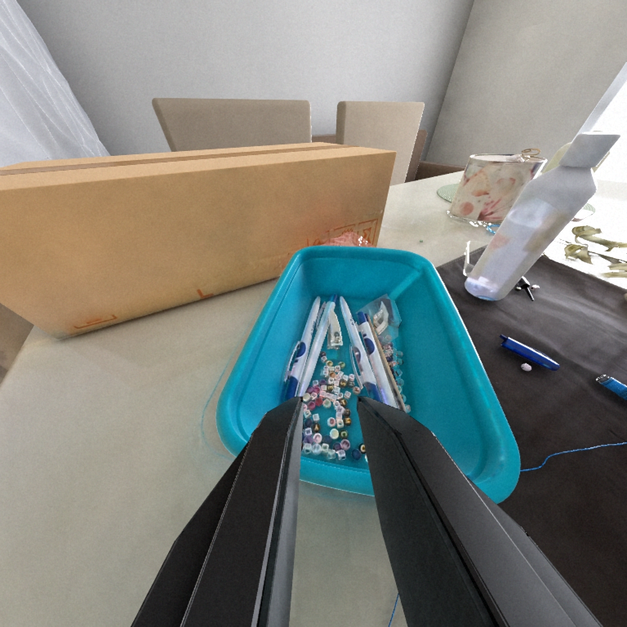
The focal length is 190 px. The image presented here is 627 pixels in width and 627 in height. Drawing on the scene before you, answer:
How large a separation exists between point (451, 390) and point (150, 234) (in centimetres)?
30.7

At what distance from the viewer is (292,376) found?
0.563 feet

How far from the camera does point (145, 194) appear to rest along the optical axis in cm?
18.7

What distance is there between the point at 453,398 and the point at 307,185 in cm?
26.9

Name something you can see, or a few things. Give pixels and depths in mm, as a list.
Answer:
- cardboard box [86,276]: 205 mm
- small clear bag [385,330]: 210 mm
- metal nail clipper [333,337]: 200 mm

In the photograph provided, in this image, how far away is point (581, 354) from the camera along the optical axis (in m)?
0.201

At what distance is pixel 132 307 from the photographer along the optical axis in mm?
244

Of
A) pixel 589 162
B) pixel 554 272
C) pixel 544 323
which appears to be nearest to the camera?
pixel 589 162

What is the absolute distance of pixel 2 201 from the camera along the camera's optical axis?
15.3 centimetres

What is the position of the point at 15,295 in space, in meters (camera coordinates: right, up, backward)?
(-0.291, 0.018, -0.189)

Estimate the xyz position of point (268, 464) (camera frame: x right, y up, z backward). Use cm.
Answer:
(-0.8, -2.5, -3.3)

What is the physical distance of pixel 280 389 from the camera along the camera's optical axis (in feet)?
0.554

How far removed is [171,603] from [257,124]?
886mm

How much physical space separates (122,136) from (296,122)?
1.162 m

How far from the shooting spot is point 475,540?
0.023 metres

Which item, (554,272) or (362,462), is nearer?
(362,462)

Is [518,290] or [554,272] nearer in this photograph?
[518,290]

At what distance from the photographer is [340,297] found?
0.832 feet
